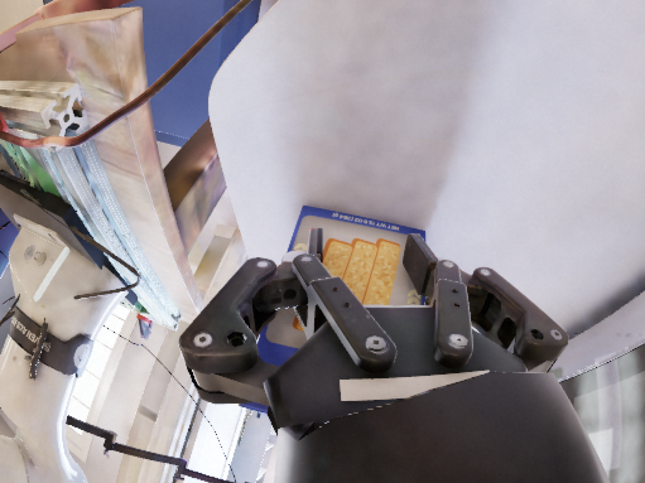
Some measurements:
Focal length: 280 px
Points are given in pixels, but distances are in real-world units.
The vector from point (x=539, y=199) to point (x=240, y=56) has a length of 19.3 cm.
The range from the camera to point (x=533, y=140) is 11.6 cm.
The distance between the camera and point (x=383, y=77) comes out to 11.6 cm.
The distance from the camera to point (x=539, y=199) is 14.3 cm.
